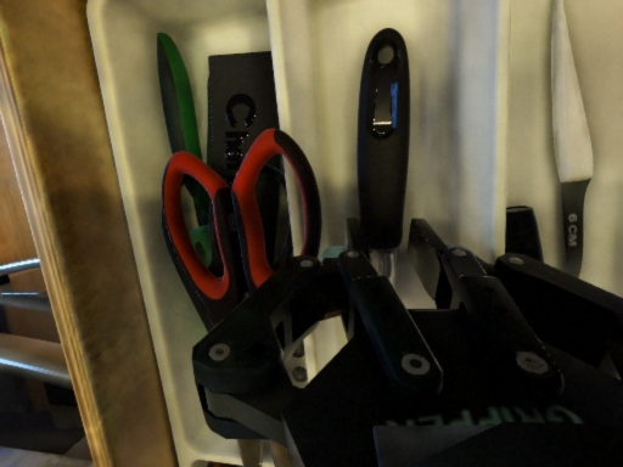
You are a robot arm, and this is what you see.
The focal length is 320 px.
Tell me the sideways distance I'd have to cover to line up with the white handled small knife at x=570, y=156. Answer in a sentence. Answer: With respect to the gripper tips, the lateral displacement of the white handled small knife at x=570, y=156 is 8.9 centimeters right.
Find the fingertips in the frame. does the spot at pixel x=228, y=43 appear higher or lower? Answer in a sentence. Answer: The spot at pixel x=228, y=43 is higher in the frame.
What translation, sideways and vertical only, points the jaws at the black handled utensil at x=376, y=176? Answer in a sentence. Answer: Lining up the fingers on the black handled utensil at x=376, y=176 means moving them 0.4 centimeters left and 2.9 centimeters up.
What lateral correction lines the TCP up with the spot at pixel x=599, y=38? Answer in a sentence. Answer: Compared with the fingertips, the spot at pixel x=599, y=38 sits off to the side by 9.8 centimeters right.
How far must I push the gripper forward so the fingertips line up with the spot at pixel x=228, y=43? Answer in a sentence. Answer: The axial distance from the jaws to the spot at pixel x=228, y=43 is 6.6 centimeters.
